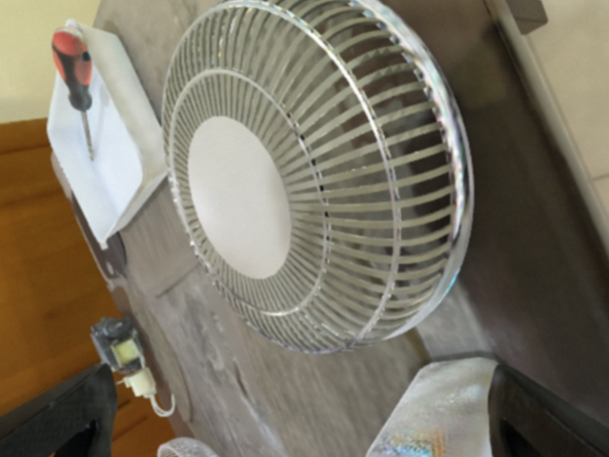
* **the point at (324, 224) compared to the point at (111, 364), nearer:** point at (324, 224)
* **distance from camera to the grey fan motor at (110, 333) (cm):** 57
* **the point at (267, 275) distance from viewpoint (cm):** 21
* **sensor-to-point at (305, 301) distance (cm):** 20
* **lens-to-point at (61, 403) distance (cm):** 8
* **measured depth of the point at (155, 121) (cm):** 35
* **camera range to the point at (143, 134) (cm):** 34
